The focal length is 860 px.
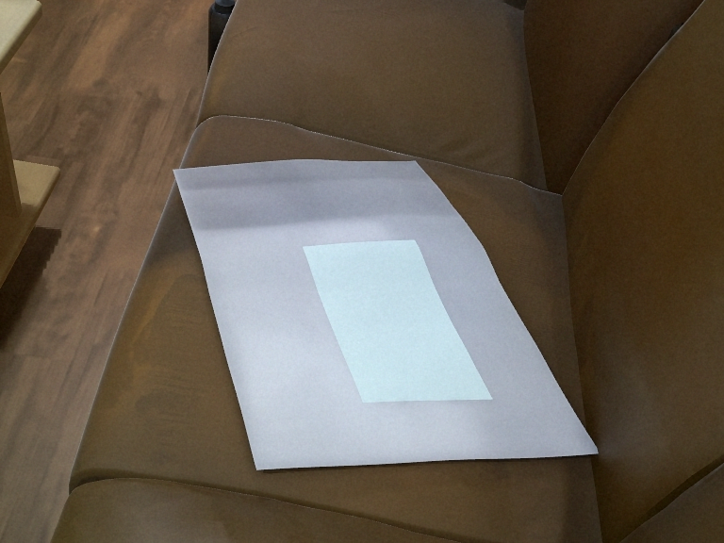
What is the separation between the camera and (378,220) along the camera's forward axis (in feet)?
3.40

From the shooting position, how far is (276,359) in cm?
87.8

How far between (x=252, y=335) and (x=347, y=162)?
12.99 inches

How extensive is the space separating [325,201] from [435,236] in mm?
140

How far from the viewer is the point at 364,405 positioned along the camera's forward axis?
86.3cm

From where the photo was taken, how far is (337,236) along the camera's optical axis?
100.2 centimetres

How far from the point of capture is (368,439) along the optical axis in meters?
0.84

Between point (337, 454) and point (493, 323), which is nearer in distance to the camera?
point (337, 454)

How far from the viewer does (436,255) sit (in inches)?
40.09

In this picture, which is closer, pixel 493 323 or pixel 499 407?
pixel 499 407

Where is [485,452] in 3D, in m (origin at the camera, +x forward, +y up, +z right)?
(0.867, -0.184, 0.125)

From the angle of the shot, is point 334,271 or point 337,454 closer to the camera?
point 337,454

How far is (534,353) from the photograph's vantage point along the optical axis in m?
0.97

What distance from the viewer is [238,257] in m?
0.95

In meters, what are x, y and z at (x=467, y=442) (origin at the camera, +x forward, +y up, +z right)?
(0.868, -0.173, 0.107)

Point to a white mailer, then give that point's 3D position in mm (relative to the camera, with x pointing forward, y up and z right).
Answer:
(374, 353), at (911, -88, 14)

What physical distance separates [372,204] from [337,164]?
9.5 cm

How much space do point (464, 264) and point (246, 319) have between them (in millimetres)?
279
